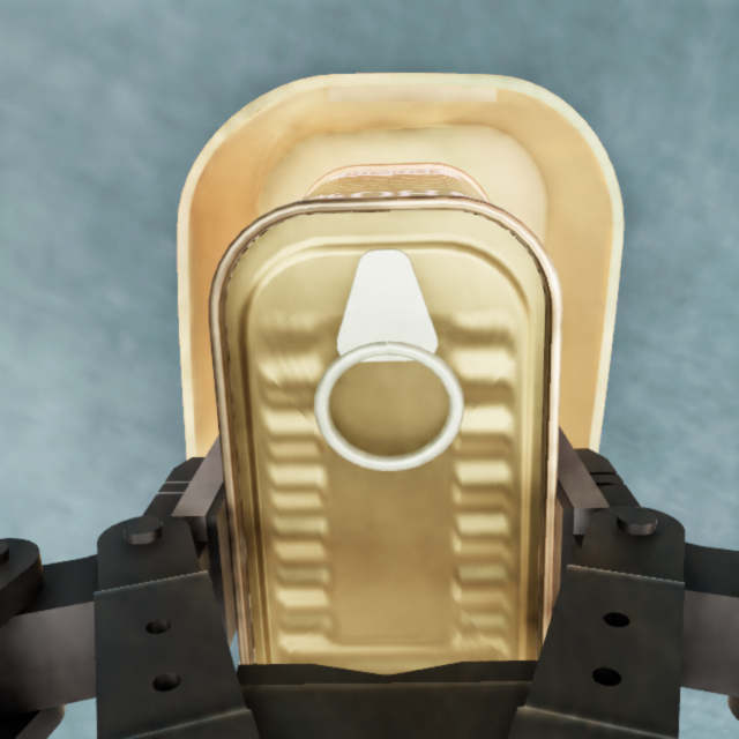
Measured point to point, the surface at <554, 453> and the surface at <607, 392> are 18.2cm apart.
Of the two, the surface at <147, 285> and the surface at <265, 461>, the one nearest the camera is the surface at <265, 461>.
The surface at <554, 453> sits 11.8cm from the camera.
Along the camera's viewing axis, the surface at <419, 111> is 24.1cm out.
The image puts the surface at <607, 392> at a depth of 29.1cm.
